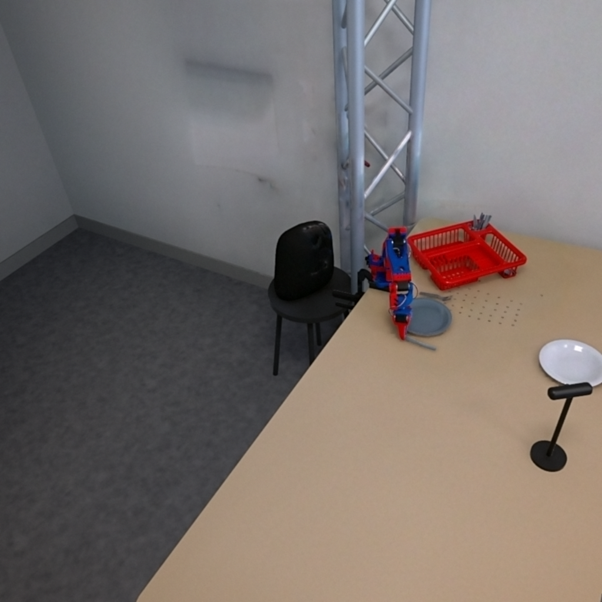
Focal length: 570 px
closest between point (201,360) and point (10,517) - Point (10,517)
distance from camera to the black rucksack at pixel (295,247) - 2.00 meters
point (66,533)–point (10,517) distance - 0.25 meters
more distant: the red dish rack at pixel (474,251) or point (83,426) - Point (83,426)
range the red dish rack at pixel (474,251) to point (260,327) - 1.26 meters
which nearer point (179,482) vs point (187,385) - Point (179,482)
